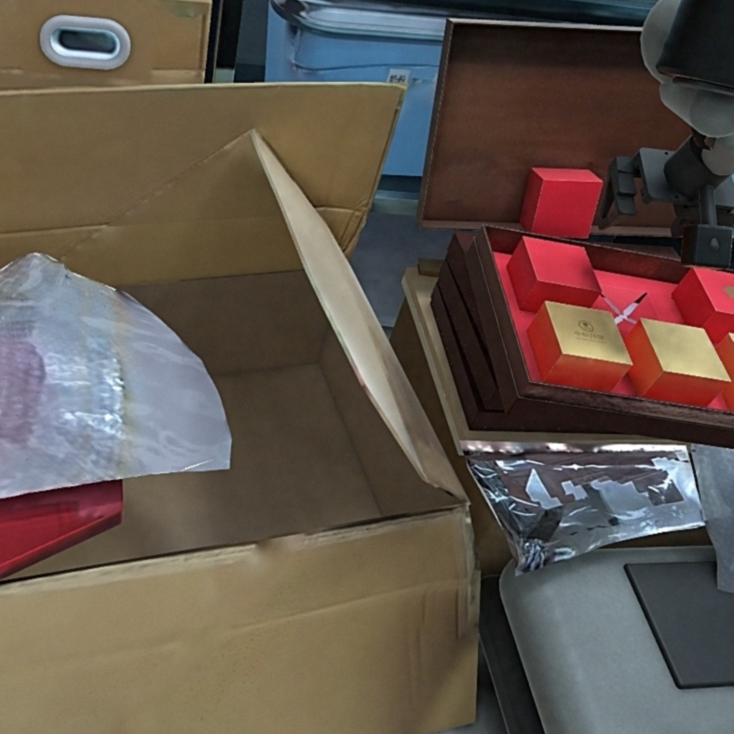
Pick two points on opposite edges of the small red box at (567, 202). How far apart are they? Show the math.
Real size ≈ 9.3 cm
Endpoints: (525, 193), (595, 209)
Size in pixels = √((595 - 525)² + (209 - 193)²) = 72 px
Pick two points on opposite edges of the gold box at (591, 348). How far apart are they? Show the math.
Real size ≈ 10.5 cm
Endpoints: (528, 339), (628, 354)
Size in pixels = √((628 - 528)² + (354 - 339)²) = 101 px
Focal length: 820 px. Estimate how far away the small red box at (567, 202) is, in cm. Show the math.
Distance from the camera = focal length × real size / size in pixels = 820 × 9.3 / 72 = 105.9 cm
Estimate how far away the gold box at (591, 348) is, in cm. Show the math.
Distance from the camera = focal length × real size / size in pixels = 820 × 10.5 / 101 = 85.2 cm
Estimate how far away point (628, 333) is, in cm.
98.8
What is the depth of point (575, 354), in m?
0.861
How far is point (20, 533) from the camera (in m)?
0.853
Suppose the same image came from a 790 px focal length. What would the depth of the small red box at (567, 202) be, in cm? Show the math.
Distance from the camera = focal length × real size / size in pixels = 790 × 9.3 / 72 = 102.0 cm
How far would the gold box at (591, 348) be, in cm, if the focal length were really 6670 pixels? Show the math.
Distance from the camera = focal length × real size / size in pixels = 6670 × 10.5 / 101 = 693.4 cm
